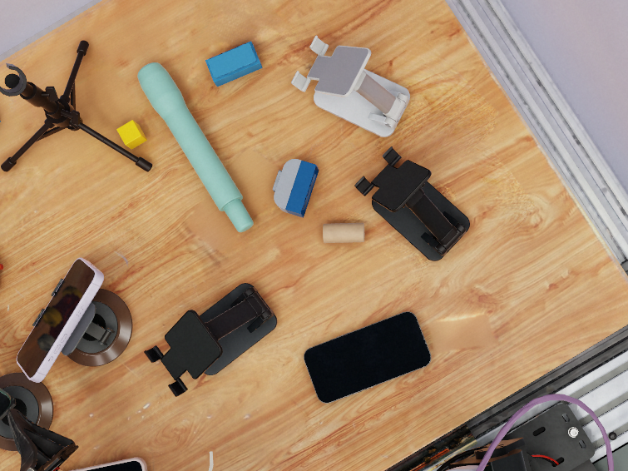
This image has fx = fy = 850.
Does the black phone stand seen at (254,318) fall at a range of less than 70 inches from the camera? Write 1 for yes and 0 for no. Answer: 1
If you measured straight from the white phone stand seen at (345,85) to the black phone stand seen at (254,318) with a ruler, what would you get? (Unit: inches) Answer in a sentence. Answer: The estimated distance from the black phone stand seen at (254,318) to the white phone stand seen at (345,85) is 12.0 inches.
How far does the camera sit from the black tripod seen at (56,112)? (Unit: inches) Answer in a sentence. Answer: The black tripod seen at (56,112) sits 40.4 inches from the camera.
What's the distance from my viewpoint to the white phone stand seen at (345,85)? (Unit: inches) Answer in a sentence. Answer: From the lens, the white phone stand seen at (345,85) is about 38.8 inches away.
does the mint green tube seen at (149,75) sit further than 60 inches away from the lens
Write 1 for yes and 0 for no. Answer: 0
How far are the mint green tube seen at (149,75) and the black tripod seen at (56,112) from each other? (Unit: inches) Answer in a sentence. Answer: distance from the mint green tube seen at (149,75) to the black tripod seen at (56,112) is roughly 4.9 inches
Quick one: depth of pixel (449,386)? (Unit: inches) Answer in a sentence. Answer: Pixel (449,386) is at a depth of 40.2 inches.
